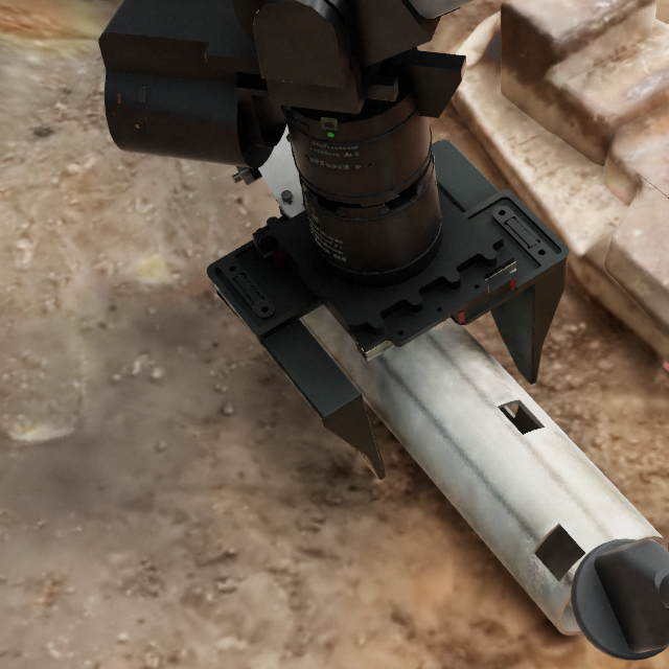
1. I want to know how far pixel (272,40) is from the camera. Measure in m.
Approximately 0.518 m.
2. Not the pixel distance, the real one: how far is pixel (523,528) from pixel (575,64) in m?
Looks like 0.277 m.
3. Is it pixel (547,274) or pixel (606,625) that's closer to the camera?
Pixel (606,625) is closer to the camera.
4. quick q: pixel (523,528) under 1.4 m from the cam? (yes/no)
Yes
5. In this photo, does pixel (371,92) lie less than 0.77 m from the point the shot was taken from? (yes/no)
Yes
6. How far from pixel (371,92) is pixel (547,274) in m?
Close to 0.155 m.
7. What distance is pixel (328,160) from the camera at in m?
I'd say 0.583 m.
8. How far does the camera sit from pixel (575,64) in m?
About 0.793 m from the camera.
